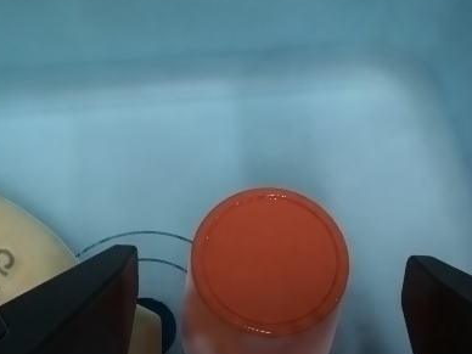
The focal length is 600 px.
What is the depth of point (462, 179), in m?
0.176
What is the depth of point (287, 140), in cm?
18.9
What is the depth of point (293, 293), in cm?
11.2
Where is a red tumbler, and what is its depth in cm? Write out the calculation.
Location: (251, 258)
Opposite edges: (186, 281), (340, 312)
Span in the image = sqrt((340 - 186)**2 + (312 - 281)**2) = 157 px
Actual span ~ 3.0 cm
Distance = focal length * actual span / span in the image = 600 * 3.0 / 157 = 11.5 cm
